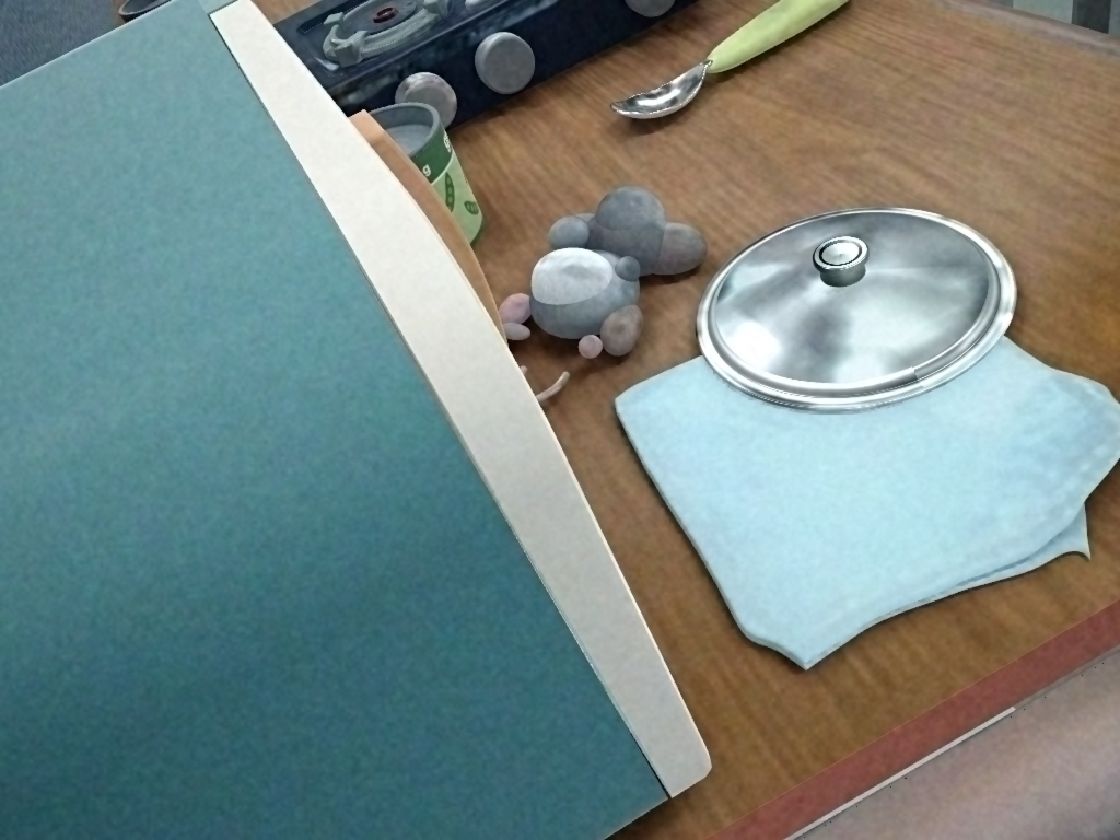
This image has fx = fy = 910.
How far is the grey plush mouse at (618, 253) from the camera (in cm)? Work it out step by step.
Physical span ≈ 6.4 cm
Opposite edges: (553, 335), (660, 202)
Span in the image = √((660 − 553)² + (335 − 202)²) = 171 px
Distance = focal length × physical span ÷ span in the image = 910 × 6.4 ÷ 171 = 34.1 cm
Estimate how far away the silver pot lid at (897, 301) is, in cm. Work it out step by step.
Physical span ≈ 9.8 cm
Opposite edges: (695, 336), (1015, 282)
Span in the image = √((1015 − 695)² + (336 − 282)²) = 325 px
Distance = focal length × physical span ÷ span in the image = 910 × 9.8 ÷ 325 = 27.4 cm
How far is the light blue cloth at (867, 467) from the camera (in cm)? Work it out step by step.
Physical span ≈ 11.5 cm
Opposite edges: (689, 538), (1092, 380)
Span in the image = √((1092 − 689)² + (538 − 380)²) = 433 px
Distance = focal length × physical span ÷ span in the image = 910 × 11.5 ÷ 433 = 24.2 cm
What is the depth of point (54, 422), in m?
0.110
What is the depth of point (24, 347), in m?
0.123
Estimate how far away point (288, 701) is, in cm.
12.2
